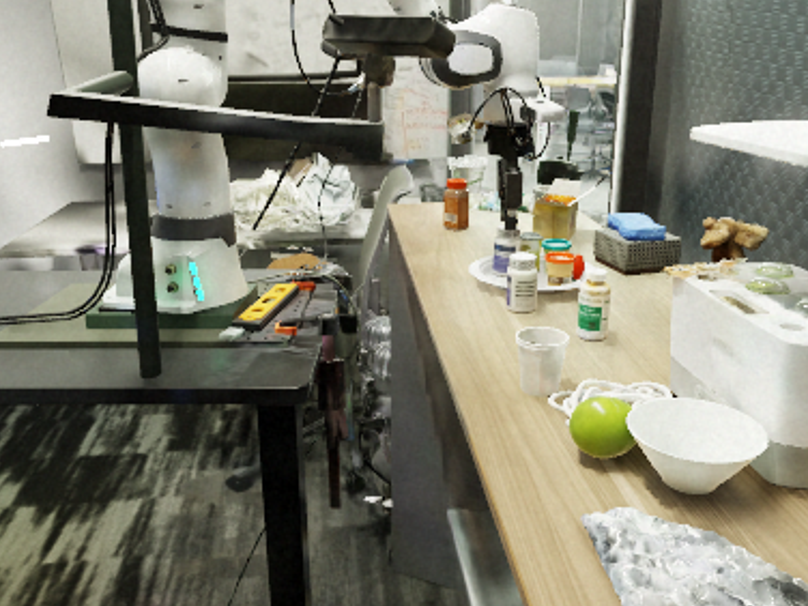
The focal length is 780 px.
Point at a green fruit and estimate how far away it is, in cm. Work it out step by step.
Pixel: (592, 415)
Edge pixels: (602, 395), (602, 457)
Span in the image = 457 − 395 = 62 px
True span ≈ 5.9 cm
Depth = focal length × true span ÷ span in the image = 780 × 5.9 ÷ 62 = 74.2 cm
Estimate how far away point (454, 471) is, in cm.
205.1
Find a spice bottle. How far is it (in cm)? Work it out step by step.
Pixel: (456, 211)
Edge pixels: (456, 189), (456, 231)
Span in the image = 231 − 189 = 42 px
True span ≈ 8.9 cm
Depth = focal length × true span ÷ span in the image = 780 × 8.9 ÷ 42 = 165.3 cm
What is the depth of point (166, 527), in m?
2.41
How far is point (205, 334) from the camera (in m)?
1.19
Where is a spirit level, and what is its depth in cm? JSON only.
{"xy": [250, 319], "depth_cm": 120.7}
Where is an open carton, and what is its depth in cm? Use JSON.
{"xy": [553, 226], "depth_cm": 153.6}
